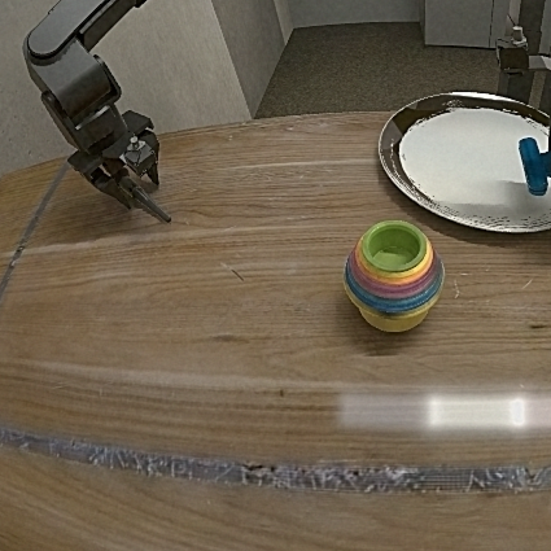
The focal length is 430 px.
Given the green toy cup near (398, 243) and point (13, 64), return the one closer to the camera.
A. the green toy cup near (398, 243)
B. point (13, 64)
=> A. the green toy cup near (398, 243)
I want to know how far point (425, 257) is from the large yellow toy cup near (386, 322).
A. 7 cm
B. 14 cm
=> A. 7 cm
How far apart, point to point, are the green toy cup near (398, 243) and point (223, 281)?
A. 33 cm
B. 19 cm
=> B. 19 cm
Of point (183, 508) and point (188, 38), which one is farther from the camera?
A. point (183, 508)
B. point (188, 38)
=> B. point (188, 38)
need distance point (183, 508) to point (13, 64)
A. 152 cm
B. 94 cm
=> B. 94 cm
